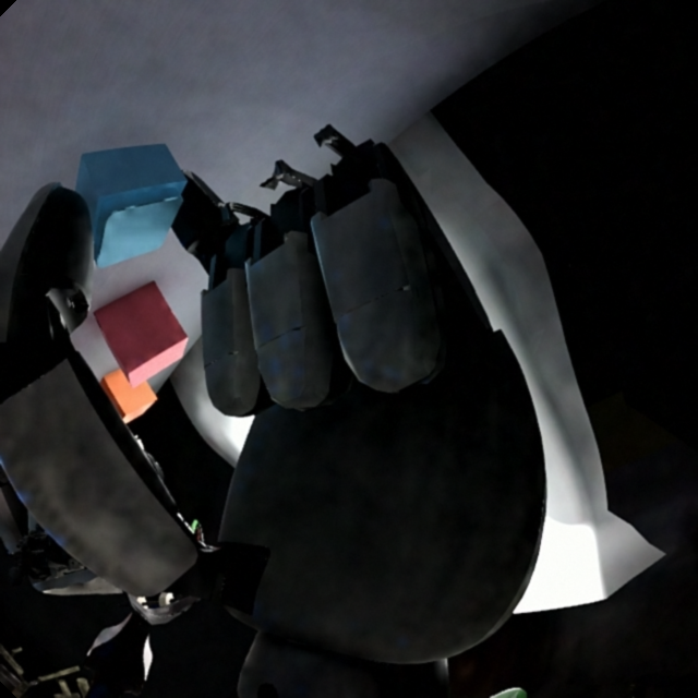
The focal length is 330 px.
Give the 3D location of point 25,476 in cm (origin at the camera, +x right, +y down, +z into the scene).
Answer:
(-5.6, 2.2, 3.5)

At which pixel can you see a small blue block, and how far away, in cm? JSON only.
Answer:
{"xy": [139, 224], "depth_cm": 7.9}

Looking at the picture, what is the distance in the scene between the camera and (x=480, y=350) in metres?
0.073

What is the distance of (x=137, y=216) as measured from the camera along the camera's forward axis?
0.075 meters

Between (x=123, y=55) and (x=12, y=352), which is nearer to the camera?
(x=12, y=352)

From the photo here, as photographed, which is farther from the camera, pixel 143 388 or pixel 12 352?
pixel 143 388

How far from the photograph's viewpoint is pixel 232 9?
71mm

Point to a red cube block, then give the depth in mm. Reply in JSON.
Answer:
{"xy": [143, 316], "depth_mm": 229}

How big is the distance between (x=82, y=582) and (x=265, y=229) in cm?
21.5

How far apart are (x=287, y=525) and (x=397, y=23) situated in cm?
22.7

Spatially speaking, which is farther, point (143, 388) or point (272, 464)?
point (143, 388)

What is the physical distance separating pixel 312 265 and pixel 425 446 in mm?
41

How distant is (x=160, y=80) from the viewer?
85 mm

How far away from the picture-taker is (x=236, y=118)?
138 millimetres

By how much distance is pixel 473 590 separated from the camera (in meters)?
0.040

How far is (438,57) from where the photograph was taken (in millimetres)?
165

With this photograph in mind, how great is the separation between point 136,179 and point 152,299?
0.638ft

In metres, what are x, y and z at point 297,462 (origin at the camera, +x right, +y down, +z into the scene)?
(-0.013, 0.029, 0.081)

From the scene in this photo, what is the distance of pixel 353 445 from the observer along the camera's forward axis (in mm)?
75
